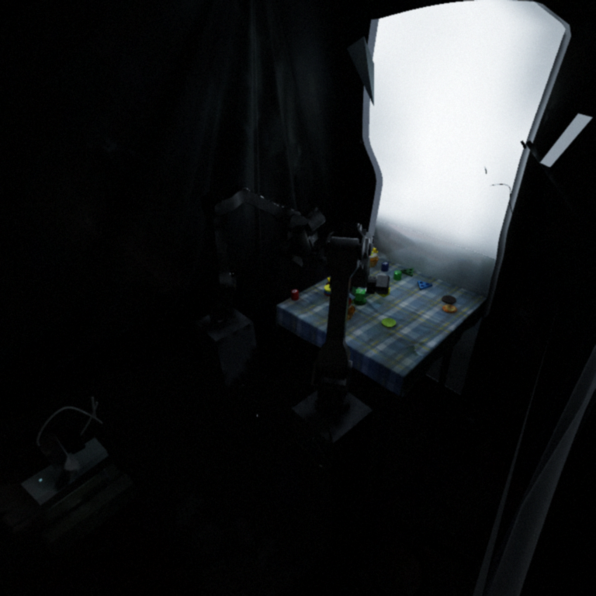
Q: Less than 100 cm between the lens and the spot at pixel 390,436?
A: No
Q: From where this photo was taken, how far away is the spot at pixel 110,545?
A: The spot at pixel 110,545 sits about 141 cm away.
Q: I need to know which is nearer the camera, the spot at pixel 344,409 or the spot at pixel 256,303.
A: It looks like the spot at pixel 344,409 is nearer.
Q: I'd like the distance from the camera to the spot at pixel 69,549.
A: It's roughly 141 cm from the lens.
Q: Distance of the spot at pixel 332,206 relative to the spot at pixel 344,409?
A: Straight line: 108 cm.
Q: If I'm looking through this camera, how far away is the spot at pixel 332,206?
A: Close to 176 cm.
Q: The spot at pixel 81,67: less than 41 cm from camera?
A: No
